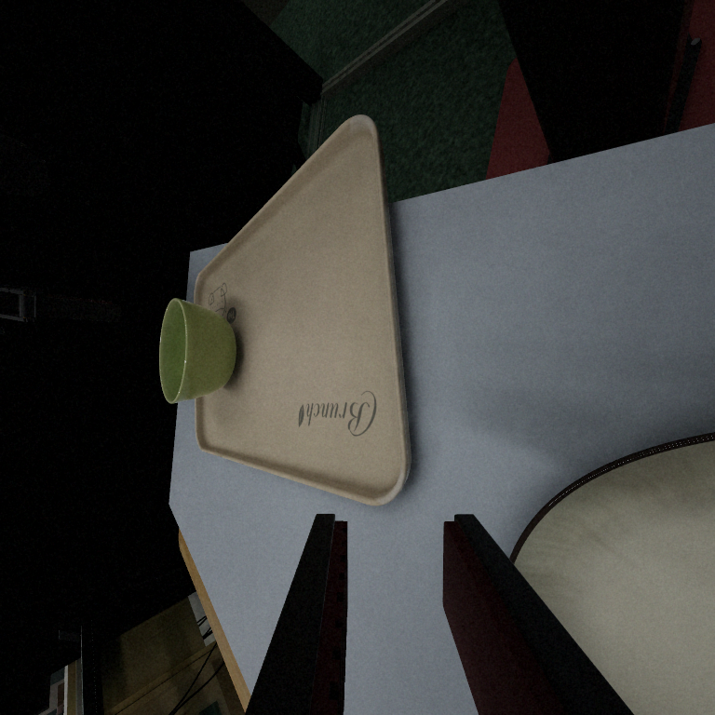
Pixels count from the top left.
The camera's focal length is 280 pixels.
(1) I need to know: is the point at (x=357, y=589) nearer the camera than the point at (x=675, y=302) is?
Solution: nope
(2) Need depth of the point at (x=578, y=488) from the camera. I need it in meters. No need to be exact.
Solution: 0.09 metres
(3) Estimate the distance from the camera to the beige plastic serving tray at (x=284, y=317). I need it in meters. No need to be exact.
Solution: 0.27 metres
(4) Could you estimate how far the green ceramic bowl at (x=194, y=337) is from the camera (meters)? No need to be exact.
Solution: 0.29 metres
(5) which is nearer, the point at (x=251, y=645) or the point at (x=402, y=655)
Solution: the point at (x=402, y=655)
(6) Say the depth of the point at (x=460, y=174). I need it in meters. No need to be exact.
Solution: 0.79 metres
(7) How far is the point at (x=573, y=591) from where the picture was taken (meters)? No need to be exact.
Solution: 0.10 metres
